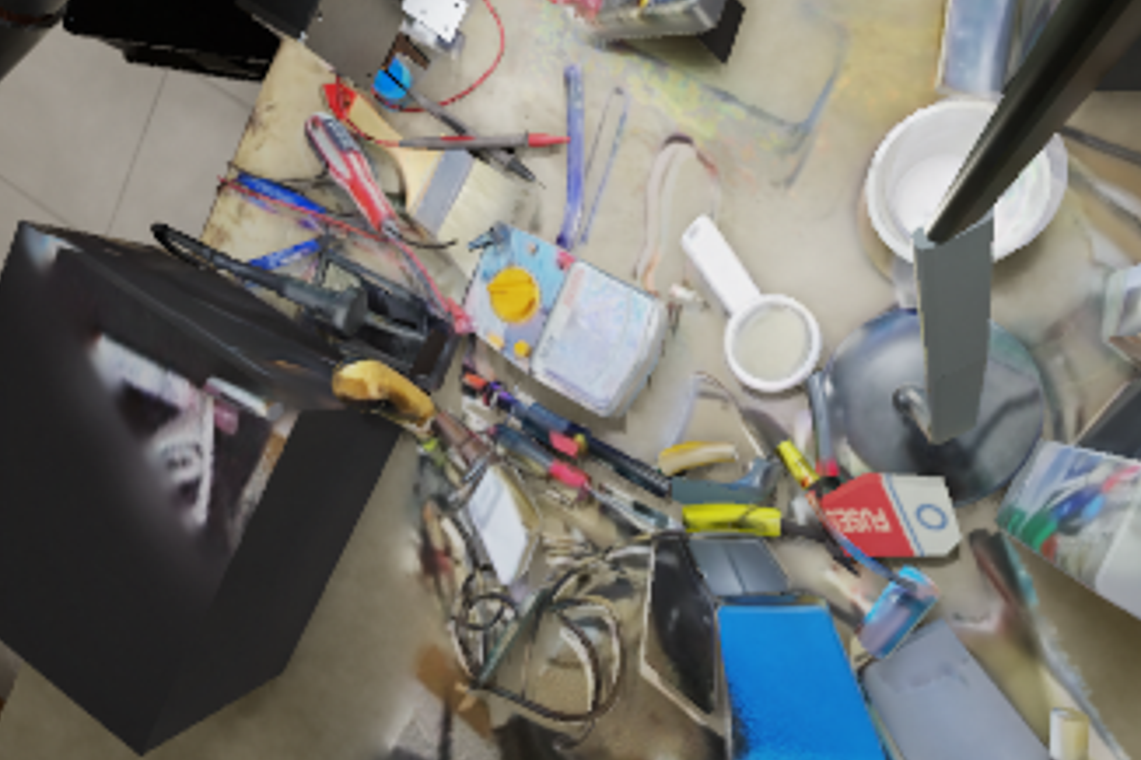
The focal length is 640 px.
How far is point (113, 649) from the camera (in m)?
0.481
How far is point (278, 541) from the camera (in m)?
0.491
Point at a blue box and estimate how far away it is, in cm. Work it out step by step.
Position in the image: (778, 660)
Opposite edges: (731, 752), (878, 740)
Apparent size = √((878 - 731)² + (752 - 740)²) = 147 px
True size ≈ 11.0 cm
Distance from the camera = focal length × true size / apparent size = 640 × 11.0 / 147 = 47.9 cm
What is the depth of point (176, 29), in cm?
91.5
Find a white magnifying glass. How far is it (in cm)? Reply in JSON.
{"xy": [775, 348], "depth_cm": 48.3}
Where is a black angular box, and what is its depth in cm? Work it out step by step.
Position in the image: (85, 404)
Opposite edges: (38, 671), (234, 280)
Apparent size = √((234 - 38)² + (671 - 280)²) = 437 px
True size ≈ 34.3 cm
Distance from the camera = focal length × true size / apparent size = 640 × 34.3 / 437 = 50.2 cm
